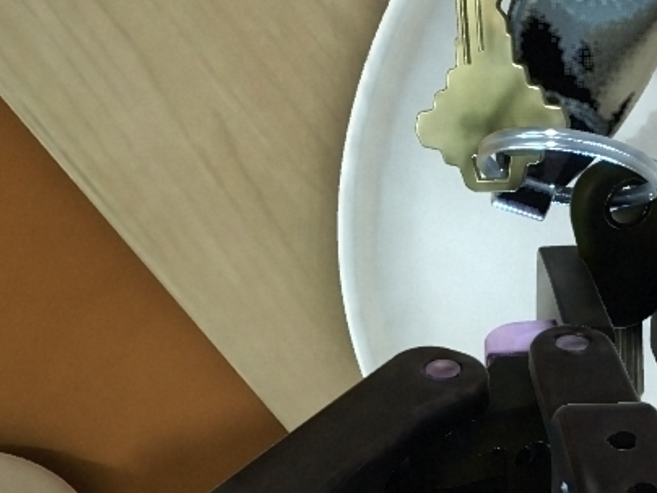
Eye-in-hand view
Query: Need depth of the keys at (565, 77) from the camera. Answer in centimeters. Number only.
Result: 14.8
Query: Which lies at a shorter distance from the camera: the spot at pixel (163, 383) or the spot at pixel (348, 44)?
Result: spot at pixel (348, 44)
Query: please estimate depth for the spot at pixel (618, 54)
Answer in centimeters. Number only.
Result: 14.6
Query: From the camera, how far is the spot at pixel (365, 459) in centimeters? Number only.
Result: 10.4
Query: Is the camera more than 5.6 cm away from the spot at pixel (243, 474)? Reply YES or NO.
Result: YES
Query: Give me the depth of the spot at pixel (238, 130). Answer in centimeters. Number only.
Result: 23.4
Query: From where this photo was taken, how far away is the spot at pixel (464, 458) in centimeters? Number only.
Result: 11.8
